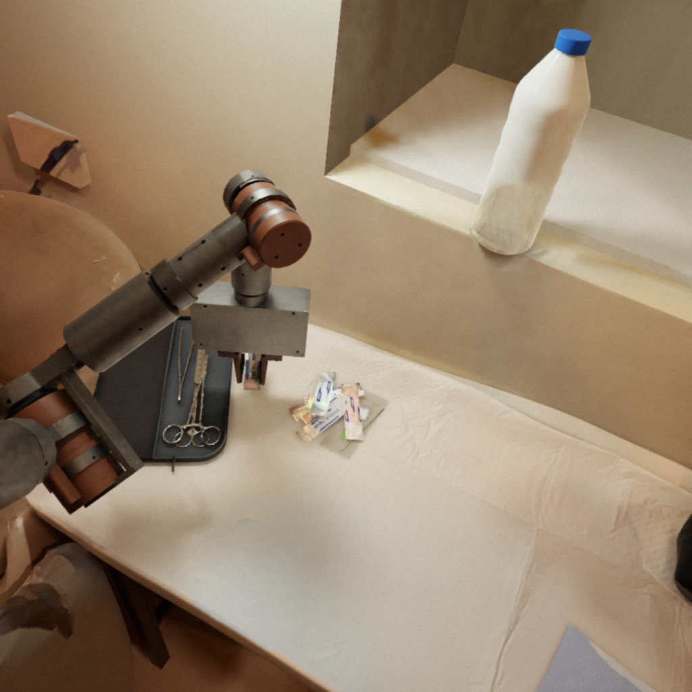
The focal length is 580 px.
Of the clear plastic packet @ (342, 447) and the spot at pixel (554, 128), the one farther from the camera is the clear plastic packet @ (342, 447).
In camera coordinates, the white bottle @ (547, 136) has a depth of 60 cm.
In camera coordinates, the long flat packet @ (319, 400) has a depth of 85 cm.
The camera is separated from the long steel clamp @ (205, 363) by 88 cm.
